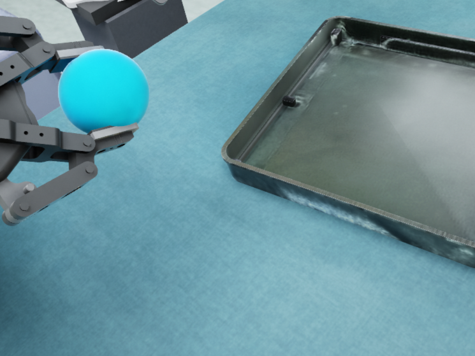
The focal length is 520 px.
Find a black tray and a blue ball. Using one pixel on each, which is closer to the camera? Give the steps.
Black tray: pixel (444, 107), depth ≈ 57.6 cm
Blue ball: pixel (95, 103), depth ≈ 34.6 cm
Comparison: 34.6 < 57.6
Closer to the camera: blue ball
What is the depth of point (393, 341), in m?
0.410
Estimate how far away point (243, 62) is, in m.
0.690
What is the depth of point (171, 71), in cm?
69.8
